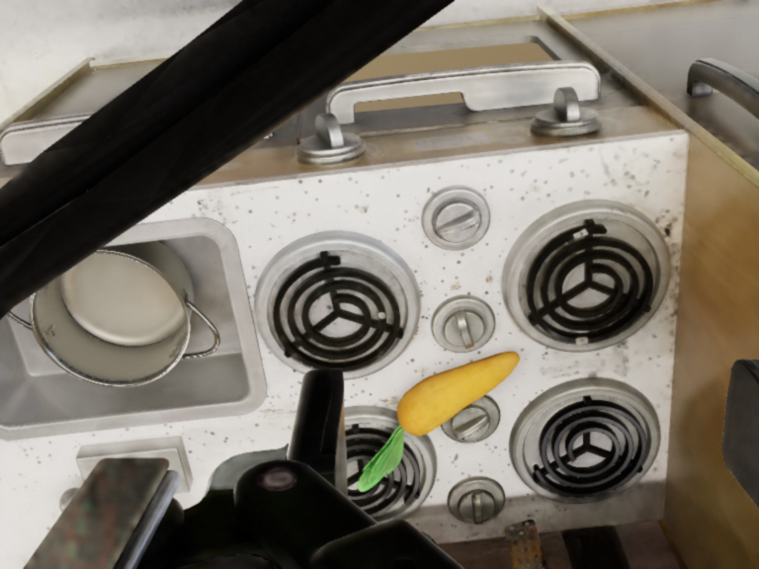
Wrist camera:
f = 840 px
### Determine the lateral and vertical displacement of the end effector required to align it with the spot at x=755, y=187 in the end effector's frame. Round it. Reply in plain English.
The sideways and vertical offset from the gripper's axis to the spot at x=755, y=187 is 21 cm right and 3 cm down.

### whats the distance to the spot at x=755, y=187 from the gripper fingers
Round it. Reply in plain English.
Right now, the spot at x=755, y=187 is 42 cm from the gripper tips.

